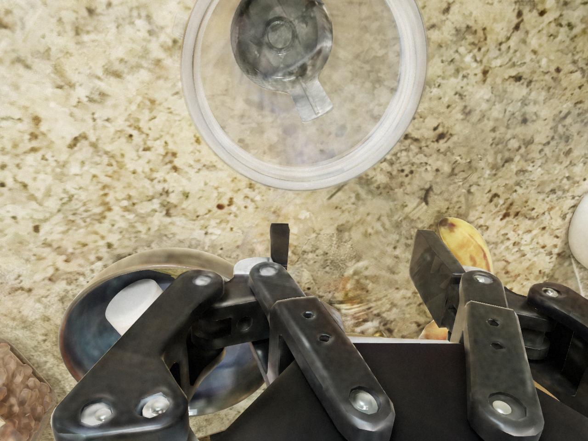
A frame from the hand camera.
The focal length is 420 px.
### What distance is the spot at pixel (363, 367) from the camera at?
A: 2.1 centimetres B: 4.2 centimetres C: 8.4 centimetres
C

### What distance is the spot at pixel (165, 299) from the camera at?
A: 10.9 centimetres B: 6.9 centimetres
A

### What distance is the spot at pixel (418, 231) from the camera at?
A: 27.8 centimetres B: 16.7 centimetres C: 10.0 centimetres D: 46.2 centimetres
B

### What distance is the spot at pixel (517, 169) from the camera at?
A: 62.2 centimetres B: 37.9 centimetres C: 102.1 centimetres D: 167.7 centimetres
B

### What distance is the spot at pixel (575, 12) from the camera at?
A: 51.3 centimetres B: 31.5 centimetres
B

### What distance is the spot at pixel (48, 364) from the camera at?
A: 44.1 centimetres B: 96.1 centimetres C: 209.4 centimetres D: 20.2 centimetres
A

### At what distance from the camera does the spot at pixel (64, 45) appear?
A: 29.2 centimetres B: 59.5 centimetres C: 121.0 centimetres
A

